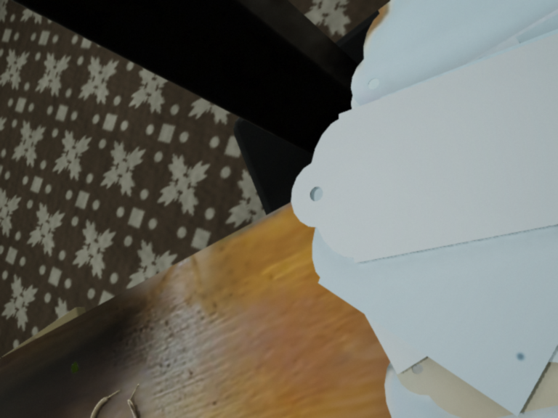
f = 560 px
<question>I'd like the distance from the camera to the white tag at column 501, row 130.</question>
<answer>about 18.1 centimeters</answer>
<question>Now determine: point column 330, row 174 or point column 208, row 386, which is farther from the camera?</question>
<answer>point column 208, row 386</answer>
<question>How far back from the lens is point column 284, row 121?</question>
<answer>about 93.9 centimeters</answer>
